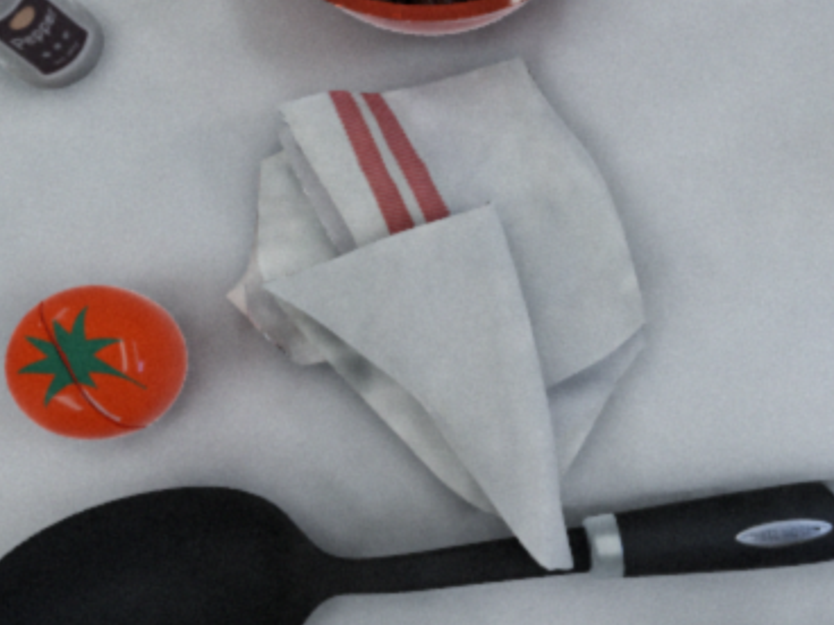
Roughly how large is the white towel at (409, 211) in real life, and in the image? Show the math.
Actual size ~ 16.9 cm
Edge pixels: (279, 104), (618, 382)
Apparent size = sqrt((618 - 279)**2 + (382 - 104)**2) = 438 px
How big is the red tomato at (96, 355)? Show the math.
Actual size ~ 5.6 cm
Edge pixels: (96, 285), (96, 438)
Apparent size = 438 - 285 = 153 px
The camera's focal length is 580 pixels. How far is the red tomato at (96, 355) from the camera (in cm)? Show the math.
Distance from the camera = focal length * actual size / apparent size = 580 * 5.6 / 153 = 21.2 cm
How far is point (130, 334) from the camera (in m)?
0.212
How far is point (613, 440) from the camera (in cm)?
24.3
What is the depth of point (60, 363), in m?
0.207
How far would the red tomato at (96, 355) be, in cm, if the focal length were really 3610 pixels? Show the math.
Distance from the camera = focal length * actual size / apparent size = 3610 * 5.6 / 153 = 132.1 cm
